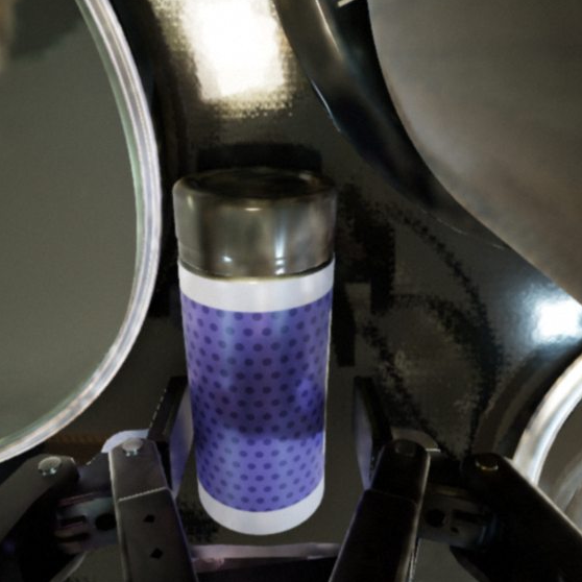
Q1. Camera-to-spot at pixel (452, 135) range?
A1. 3.5 in

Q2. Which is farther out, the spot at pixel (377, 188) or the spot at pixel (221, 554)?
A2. the spot at pixel (377, 188)

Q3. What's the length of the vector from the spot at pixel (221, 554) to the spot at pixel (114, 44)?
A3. 4.5 in

